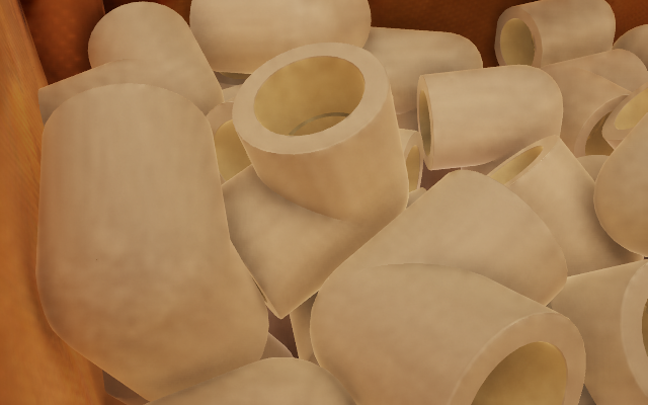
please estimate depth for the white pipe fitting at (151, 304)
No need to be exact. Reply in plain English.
From the viewpoint of this photo, the white pipe fitting at (151, 304) is 9 cm away.
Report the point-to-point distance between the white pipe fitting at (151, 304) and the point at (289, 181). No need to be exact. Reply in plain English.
Straight-line distance, the white pipe fitting at (151, 304) to the point at (289, 181): 4 cm.
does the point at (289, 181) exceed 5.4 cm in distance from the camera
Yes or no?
yes
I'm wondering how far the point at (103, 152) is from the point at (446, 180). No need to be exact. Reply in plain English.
From the point at (446, 180) to the point at (103, 152) it is 7 cm.
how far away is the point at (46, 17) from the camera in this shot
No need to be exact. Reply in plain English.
From the lens, the point at (46, 17) is about 18 cm away.
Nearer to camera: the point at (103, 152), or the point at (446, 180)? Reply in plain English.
Of the point at (103, 152) and the point at (446, 180), nearest the camera position is the point at (103, 152).
